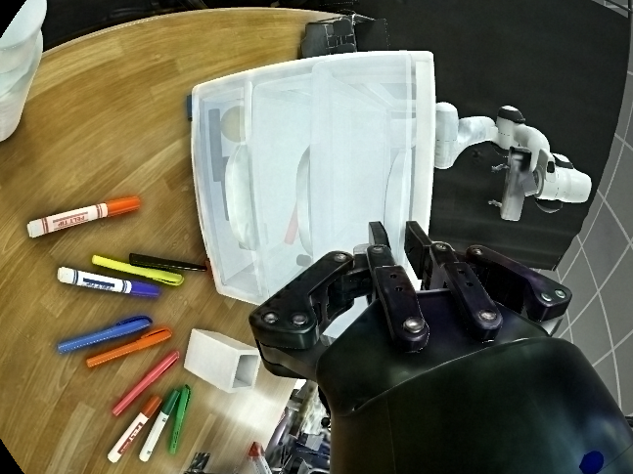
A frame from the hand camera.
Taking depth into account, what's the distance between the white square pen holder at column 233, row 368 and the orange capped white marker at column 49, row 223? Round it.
They're about 0.28 metres apart.
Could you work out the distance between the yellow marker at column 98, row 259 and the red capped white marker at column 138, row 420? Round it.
About 0.23 metres, straight-line.
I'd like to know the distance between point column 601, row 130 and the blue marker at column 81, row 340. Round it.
I get 1.80 metres.
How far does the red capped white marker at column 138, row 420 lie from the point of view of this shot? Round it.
I'd say 0.25 metres.
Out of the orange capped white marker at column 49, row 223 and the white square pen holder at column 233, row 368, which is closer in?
The orange capped white marker is closest.
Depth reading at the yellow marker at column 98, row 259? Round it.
About 0.22 metres.
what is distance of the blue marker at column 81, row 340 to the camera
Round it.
I'd estimate 0.20 metres.
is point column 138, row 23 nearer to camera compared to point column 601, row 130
yes
